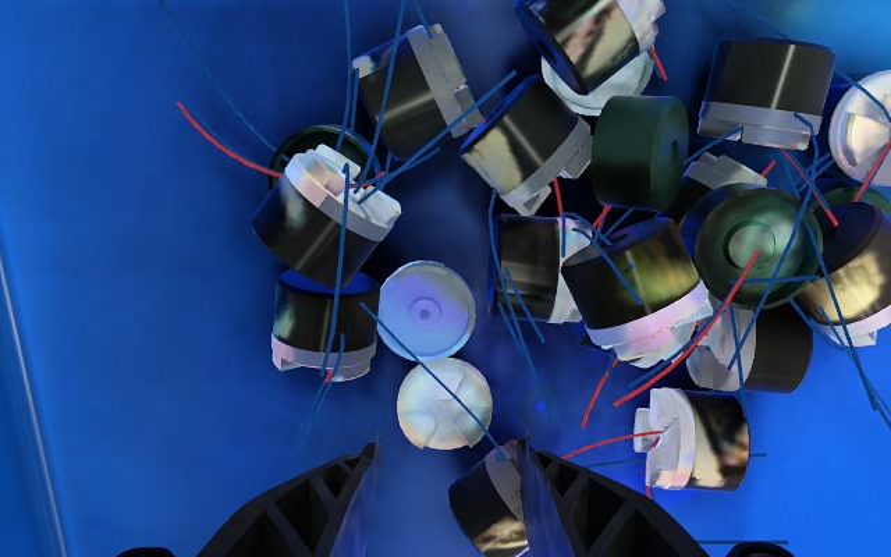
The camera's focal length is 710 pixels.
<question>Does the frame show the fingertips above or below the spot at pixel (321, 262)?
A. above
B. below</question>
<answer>B.</answer>
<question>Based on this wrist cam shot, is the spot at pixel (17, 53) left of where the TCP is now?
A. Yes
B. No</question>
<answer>A.</answer>
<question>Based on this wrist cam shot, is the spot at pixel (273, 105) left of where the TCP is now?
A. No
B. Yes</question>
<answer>B.</answer>
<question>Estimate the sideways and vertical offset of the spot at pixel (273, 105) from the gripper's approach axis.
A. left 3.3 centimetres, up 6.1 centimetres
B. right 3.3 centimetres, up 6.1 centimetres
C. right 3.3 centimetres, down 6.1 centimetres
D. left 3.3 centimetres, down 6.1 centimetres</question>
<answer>A.</answer>
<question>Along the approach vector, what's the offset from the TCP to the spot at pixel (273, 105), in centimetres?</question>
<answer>0.8 centimetres.</answer>
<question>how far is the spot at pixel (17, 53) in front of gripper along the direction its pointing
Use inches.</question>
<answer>0.3 inches.</answer>
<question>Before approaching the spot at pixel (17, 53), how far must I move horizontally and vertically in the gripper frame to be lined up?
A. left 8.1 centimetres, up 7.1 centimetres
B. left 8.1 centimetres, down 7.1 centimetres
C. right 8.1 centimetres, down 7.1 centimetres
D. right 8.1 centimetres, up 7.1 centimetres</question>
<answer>A.</answer>
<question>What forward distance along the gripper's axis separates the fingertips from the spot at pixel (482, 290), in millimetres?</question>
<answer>8 millimetres.</answer>
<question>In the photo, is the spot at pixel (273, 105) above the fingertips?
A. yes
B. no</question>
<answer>A.</answer>
